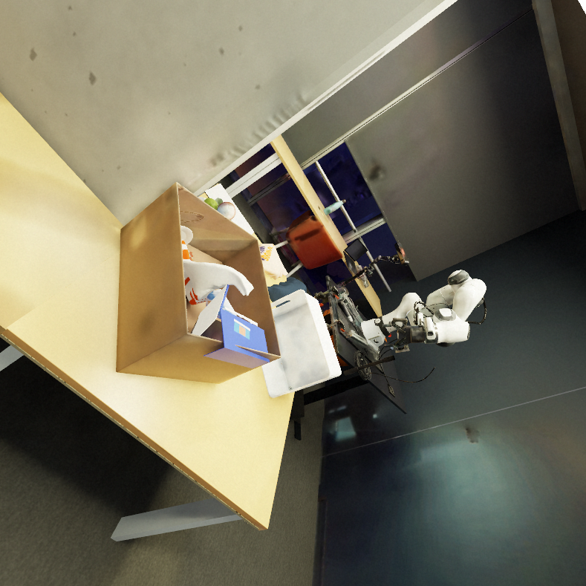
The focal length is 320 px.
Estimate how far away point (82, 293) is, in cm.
82.7
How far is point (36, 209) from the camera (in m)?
0.81
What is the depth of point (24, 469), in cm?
116.0
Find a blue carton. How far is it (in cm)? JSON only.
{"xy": [241, 330], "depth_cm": 88.6}
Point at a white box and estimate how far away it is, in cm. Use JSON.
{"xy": [307, 356], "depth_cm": 143.7}
